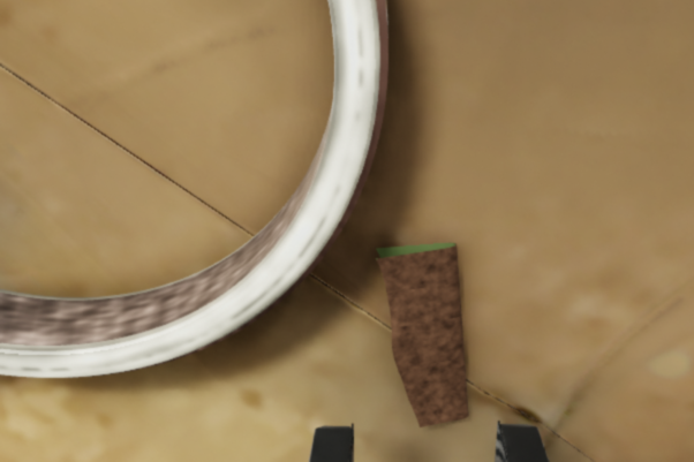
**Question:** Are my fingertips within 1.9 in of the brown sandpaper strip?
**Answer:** Yes.

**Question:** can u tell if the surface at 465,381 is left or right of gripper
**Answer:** Right.

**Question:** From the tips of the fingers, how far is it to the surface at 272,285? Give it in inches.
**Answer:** 2 in.

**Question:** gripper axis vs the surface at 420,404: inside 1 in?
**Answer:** Yes.

